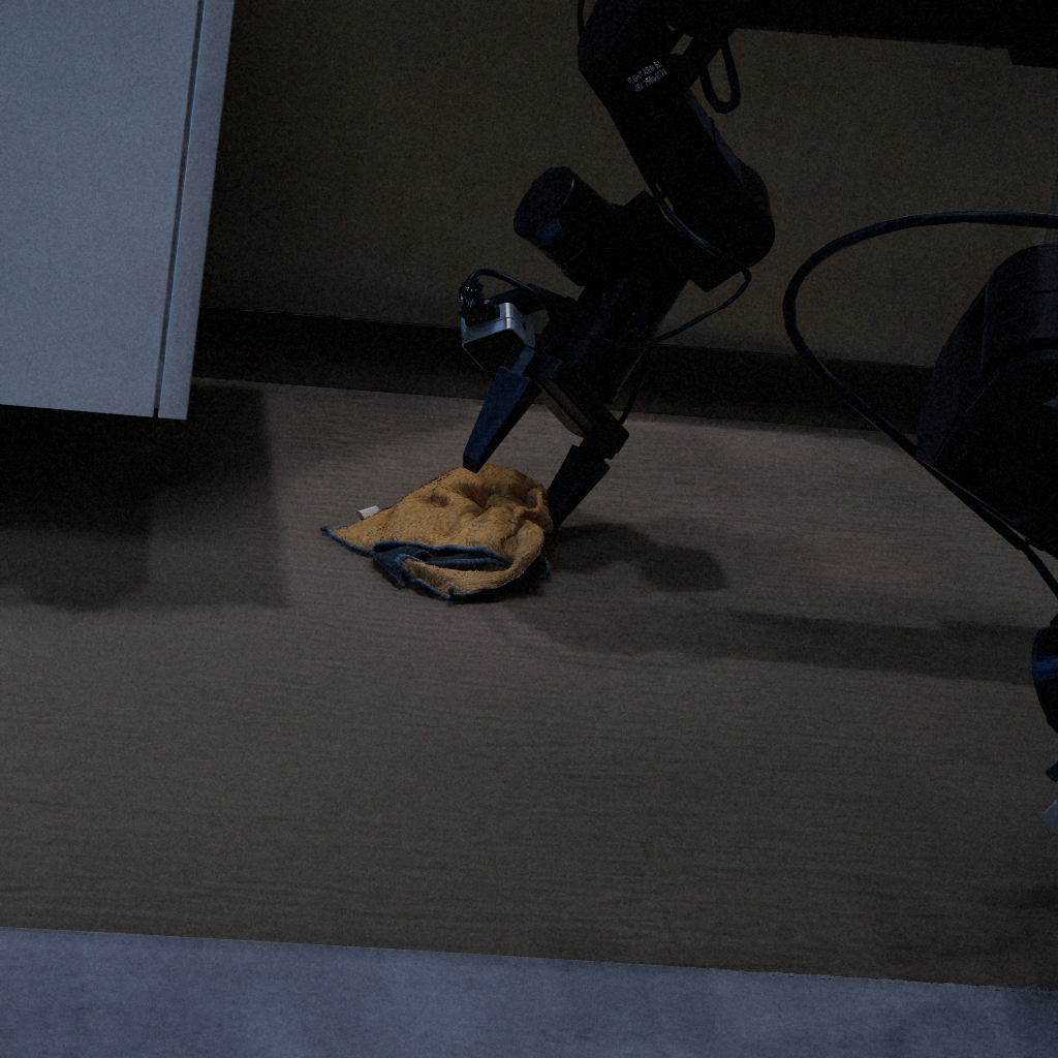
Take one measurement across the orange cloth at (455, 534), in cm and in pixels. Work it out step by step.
Real size ≈ 12.3 cm
Opposite edges: (369, 555), (549, 512)
Size in pixels = √((549 − 369)² + (555 − 512)²) = 185 px
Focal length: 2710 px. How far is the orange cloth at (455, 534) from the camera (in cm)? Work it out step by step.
Depth = focal length × real size / size in pixels = 2710 × 12.3 / 185 = 180.2 cm
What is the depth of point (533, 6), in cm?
205.5
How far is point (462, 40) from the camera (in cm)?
205.7
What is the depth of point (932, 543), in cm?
198.4
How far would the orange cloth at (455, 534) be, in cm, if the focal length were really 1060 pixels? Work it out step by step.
Depth = focal length × real size / size in pixels = 1060 × 12.3 / 185 = 70.5 cm
